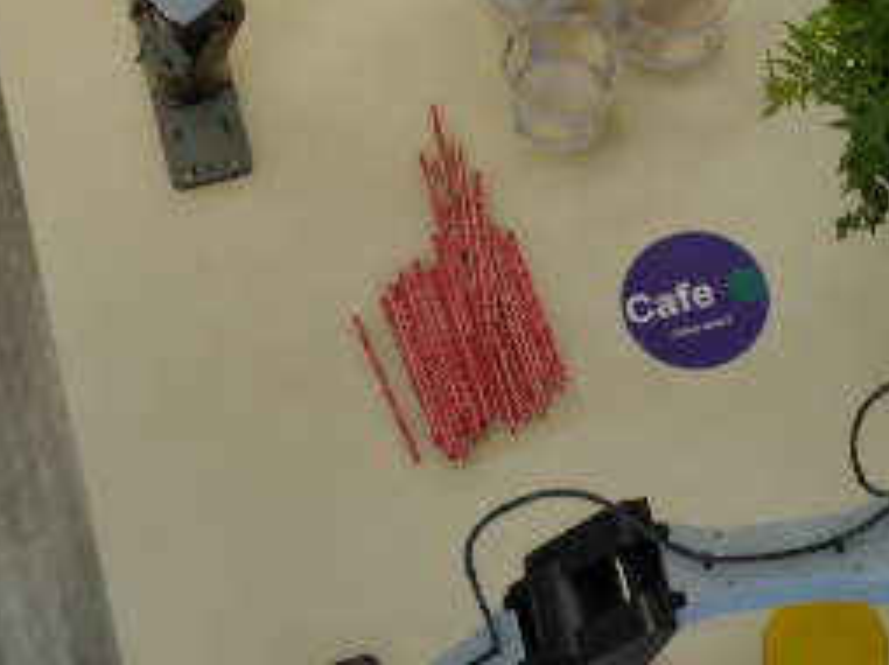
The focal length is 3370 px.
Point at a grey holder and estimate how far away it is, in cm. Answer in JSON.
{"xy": [677, 29], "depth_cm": 271.9}
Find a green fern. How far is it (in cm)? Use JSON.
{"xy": [887, 131], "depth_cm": 259.9}
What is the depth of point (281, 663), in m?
2.58
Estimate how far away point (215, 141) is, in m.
2.77
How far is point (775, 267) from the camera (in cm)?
270.7
